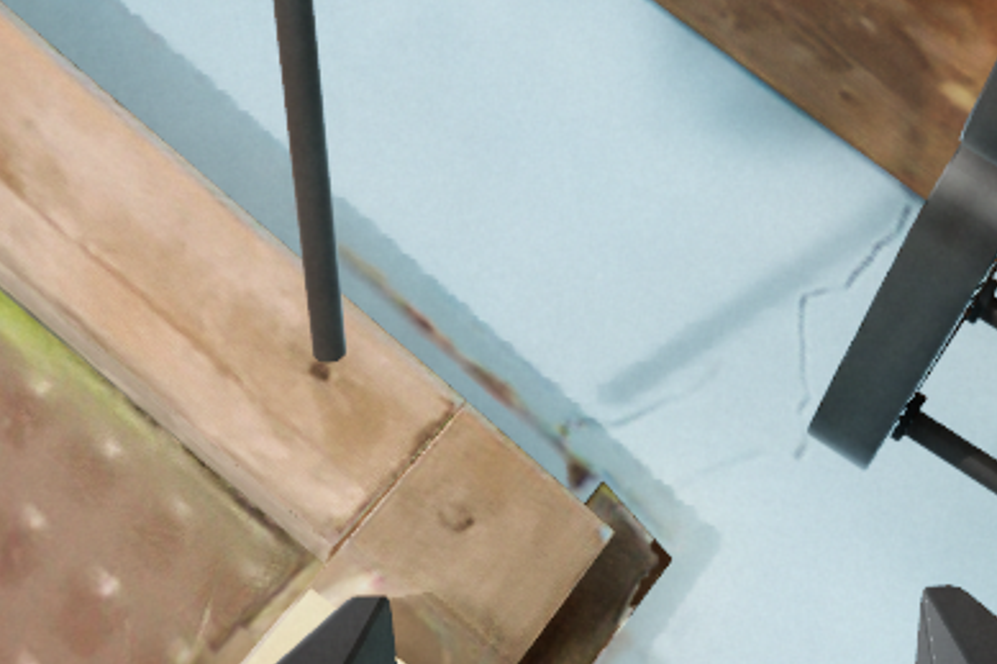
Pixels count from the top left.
<question>In this image, is the spot at pixel <19, 408> less than 900 millimeters from the tips of the fingers?</question>
<answer>yes</answer>
<question>In this image, is the spot at pixel <37, 342> less than 200 millimeters from the tips of the fingers?</question>
<answer>no</answer>
